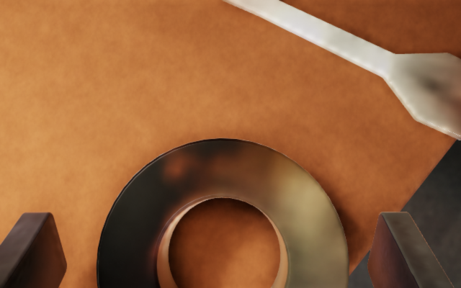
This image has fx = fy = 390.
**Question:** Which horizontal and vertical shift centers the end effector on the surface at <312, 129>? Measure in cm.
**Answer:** 3.0 cm right; 2.0 cm up

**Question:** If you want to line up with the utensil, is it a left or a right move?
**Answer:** Right

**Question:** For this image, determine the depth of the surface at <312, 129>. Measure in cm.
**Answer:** About 12.4 cm

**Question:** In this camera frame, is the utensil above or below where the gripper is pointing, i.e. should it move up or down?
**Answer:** Up

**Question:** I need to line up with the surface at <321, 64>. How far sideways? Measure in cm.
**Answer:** 3.3 cm right

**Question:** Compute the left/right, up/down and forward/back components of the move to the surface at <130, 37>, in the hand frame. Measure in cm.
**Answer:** 2.9 cm left; 4.4 cm up; 3.5 cm forward

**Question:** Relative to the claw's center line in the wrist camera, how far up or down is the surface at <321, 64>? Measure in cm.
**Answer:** 3.7 cm up

